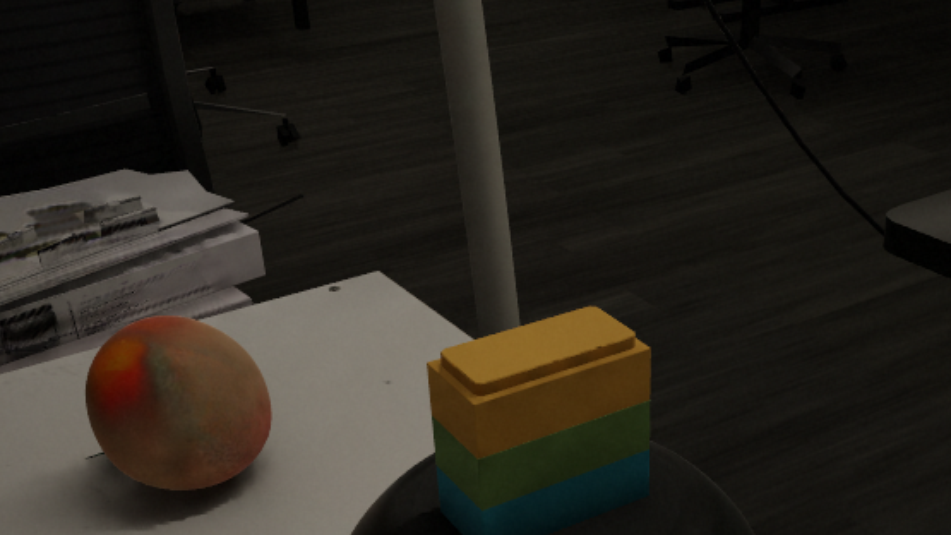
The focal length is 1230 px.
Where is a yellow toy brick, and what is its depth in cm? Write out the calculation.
Position in the image: (562, 383)
Opposite edges: (431, 413), (644, 343)
Size in the image = sqrt((644 - 431)^2 + (413 - 343)^2) = 224 px
Real size ≈ 7.1 cm
Depth = focal length * real size / size in the image = 1230 * 7.1 / 224 = 39.0 cm
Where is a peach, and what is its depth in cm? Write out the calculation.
Position in the image: (170, 403)
Opposite edges: (85, 402), (270, 402)
Size in the image = 270 - 85 = 185 px
Real size ≈ 7.5 cm
Depth = focal length * real size / size in the image = 1230 * 7.5 / 185 = 49.9 cm
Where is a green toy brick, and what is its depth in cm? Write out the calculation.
Position in the image: (581, 450)
Opposite edges: (437, 465), (647, 450)
Size in the image = sqrt((647 - 437)^2 + (465 - 450)^2) = 211 px
Real size ≈ 7.0 cm
Depth = focal length * real size / size in the image = 1230 * 7.0 / 211 = 40.8 cm
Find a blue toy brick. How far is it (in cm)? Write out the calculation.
Position in the image: (542, 510)
Opposite edges: (442, 514), (642, 498)
Size in the image = sqrt((642 - 442)^2 + (514 - 498)^2) = 201 px
Real size ≈ 6.8 cm
Depth = focal length * real size / size in the image = 1230 * 6.8 / 201 = 41.6 cm
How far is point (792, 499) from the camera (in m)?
2.005
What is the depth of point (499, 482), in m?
0.383
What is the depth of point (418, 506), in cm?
41.9
